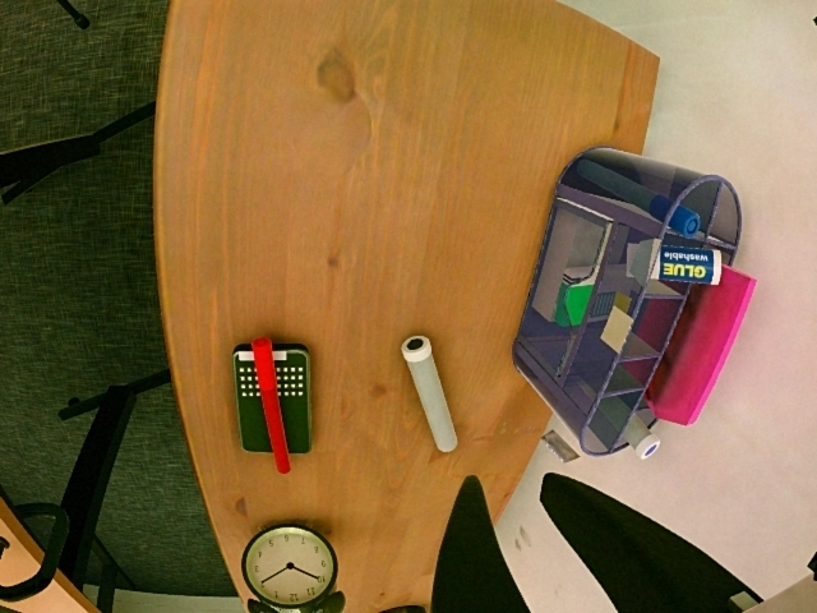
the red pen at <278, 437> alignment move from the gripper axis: left by 134 mm; down by 38 mm
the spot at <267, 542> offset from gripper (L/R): left by 178 mm
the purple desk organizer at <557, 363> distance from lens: 274 mm
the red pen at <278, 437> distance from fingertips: 203 mm
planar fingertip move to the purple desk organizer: right by 72 mm; up by 21 mm
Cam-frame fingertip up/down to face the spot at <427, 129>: up
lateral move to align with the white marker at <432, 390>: left by 17 mm
